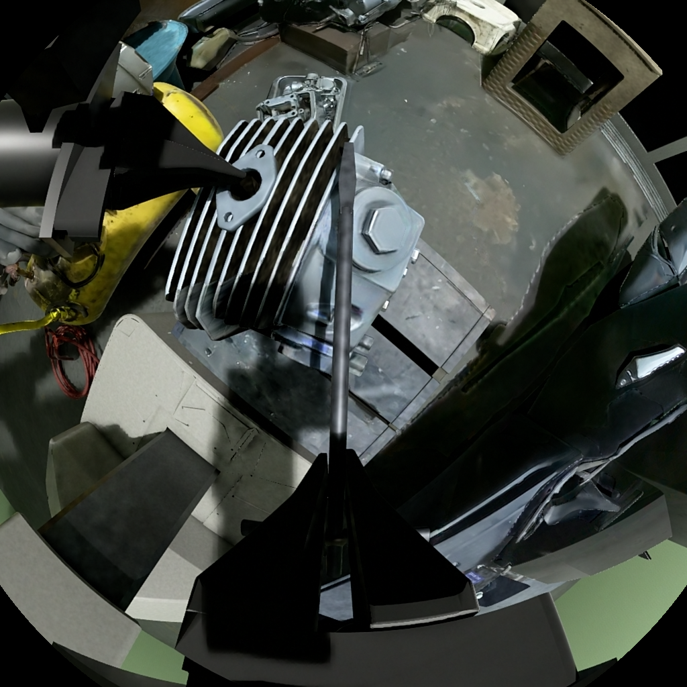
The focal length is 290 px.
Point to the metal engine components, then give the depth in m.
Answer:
(318,85), 0.494 m

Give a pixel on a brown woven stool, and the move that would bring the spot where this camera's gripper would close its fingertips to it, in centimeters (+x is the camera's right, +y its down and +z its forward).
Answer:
(556, 139), offset (62.8, -64.7, 42.1)

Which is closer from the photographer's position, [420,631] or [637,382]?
[420,631]

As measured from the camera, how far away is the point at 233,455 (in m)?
0.429

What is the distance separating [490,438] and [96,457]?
0.712 metres

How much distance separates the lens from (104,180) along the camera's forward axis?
0.075 meters

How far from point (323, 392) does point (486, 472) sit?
26.4 cm

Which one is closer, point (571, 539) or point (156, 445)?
point (571, 539)

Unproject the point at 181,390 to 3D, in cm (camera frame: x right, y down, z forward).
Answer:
(-26.3, 7.6, 41.5)

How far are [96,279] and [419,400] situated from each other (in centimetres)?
62.6

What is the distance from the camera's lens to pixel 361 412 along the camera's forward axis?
0.322 meters

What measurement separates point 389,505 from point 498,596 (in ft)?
2.214

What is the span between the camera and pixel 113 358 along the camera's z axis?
406mm

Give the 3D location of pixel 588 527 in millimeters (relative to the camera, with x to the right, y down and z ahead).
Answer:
(304, 228, 213)

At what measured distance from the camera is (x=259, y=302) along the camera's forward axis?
0.598 feet

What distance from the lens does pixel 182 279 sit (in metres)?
0.171

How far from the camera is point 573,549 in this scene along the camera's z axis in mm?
230

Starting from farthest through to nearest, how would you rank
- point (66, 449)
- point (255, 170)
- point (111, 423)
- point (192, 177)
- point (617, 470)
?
point (111, 423), point (66, 449), point (617, 470), point (255, 170), point (192, 177)

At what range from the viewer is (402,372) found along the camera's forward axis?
0.317 m
